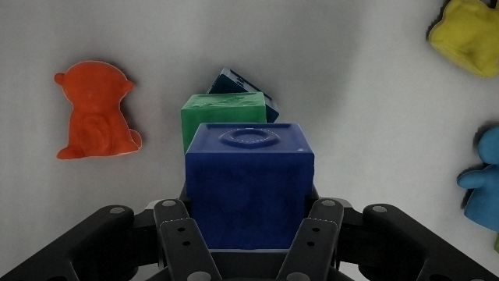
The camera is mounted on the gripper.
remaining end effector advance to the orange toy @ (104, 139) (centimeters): 12.3
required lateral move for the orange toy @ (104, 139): left
